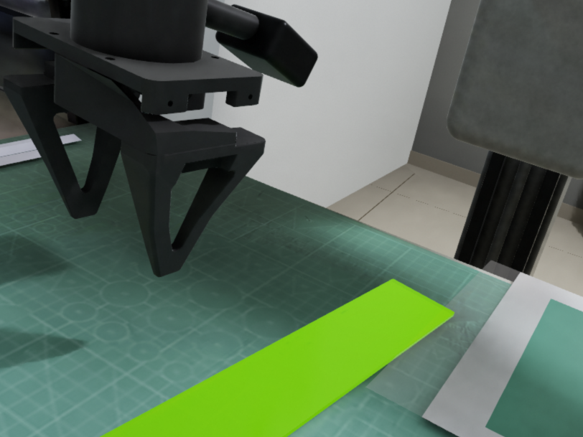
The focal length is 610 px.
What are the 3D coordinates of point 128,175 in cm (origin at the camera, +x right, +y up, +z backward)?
(-6.7, 1.8, -25.7)

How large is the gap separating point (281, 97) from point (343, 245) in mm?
1464

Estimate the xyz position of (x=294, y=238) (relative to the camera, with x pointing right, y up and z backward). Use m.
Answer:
(0.002, -0.015, -0.461)

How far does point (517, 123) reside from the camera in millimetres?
621

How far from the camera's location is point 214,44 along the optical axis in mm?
1475

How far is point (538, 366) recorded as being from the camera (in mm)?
357

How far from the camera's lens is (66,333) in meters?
0.32

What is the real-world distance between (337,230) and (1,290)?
24.4 cm

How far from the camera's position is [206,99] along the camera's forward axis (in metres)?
1.53

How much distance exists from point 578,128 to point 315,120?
61.61 inches

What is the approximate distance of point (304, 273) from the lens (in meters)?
0.42

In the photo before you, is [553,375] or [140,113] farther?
[553,375]

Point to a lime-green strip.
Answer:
(227, 430)

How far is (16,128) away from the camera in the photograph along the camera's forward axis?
0.57m

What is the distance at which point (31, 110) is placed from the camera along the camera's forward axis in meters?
0.30

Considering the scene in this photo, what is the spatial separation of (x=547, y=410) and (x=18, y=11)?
57.5 cm

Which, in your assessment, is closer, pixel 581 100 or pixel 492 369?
pixel 492 369

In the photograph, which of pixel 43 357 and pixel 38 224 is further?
pixel 38 224
